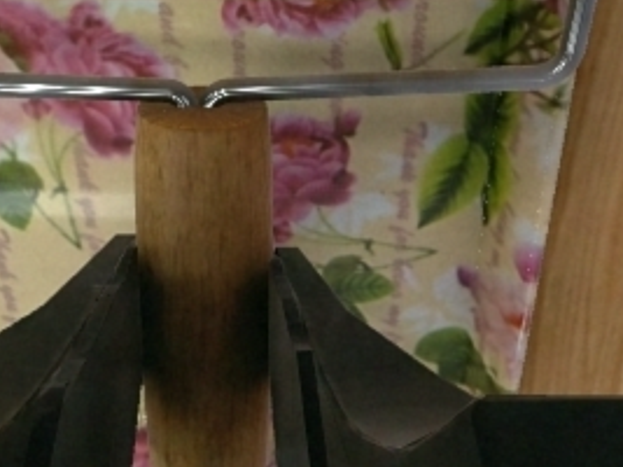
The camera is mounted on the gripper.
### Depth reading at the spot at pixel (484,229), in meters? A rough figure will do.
About 0.20 m.

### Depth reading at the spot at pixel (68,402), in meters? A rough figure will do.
About 0.08 m.

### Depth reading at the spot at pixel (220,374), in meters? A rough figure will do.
About 0.14 m.

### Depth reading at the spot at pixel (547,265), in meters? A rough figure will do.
About 0.21 m.

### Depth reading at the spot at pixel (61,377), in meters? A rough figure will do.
About 0.09 m.

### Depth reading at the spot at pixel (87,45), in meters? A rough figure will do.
About 0.17 m.

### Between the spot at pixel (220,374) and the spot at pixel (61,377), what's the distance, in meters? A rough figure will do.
About 0.05 m.

